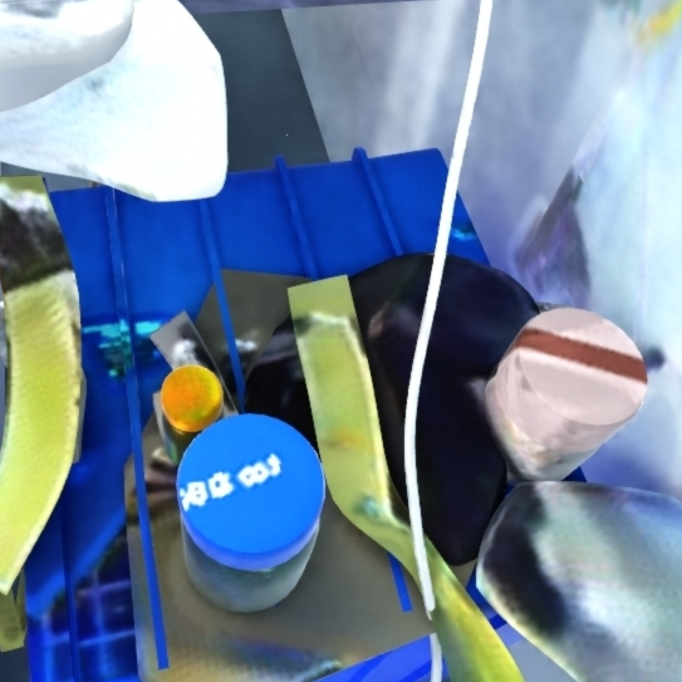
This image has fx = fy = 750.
Q: Out of the point at (646, 622) and the white cable @ (462, 128), which is closer in?
A: the white cable @ (462, 128)
Q: Between the pale pink container @ (564, 371) and the white cable @ (462, 128), what's the distance?
A: 159 millimeters
Q: Please compute the straight-line distance between the point at (646, 622) and the silvery grey packet @ (618, 570).
A: 36 millimeters
Q: Is the point at (405, 222) further away from the camera than the pale pink container @ (564, 371)?
A: yep
Q: How far into the scene is the silvery grey packet @ (618, 570), counting from the camera?
A: 505 millimeters
Q: For the point at (554, 376) and the point at (192, 259), which is farther from the camera?
A: the point at (192, 259)
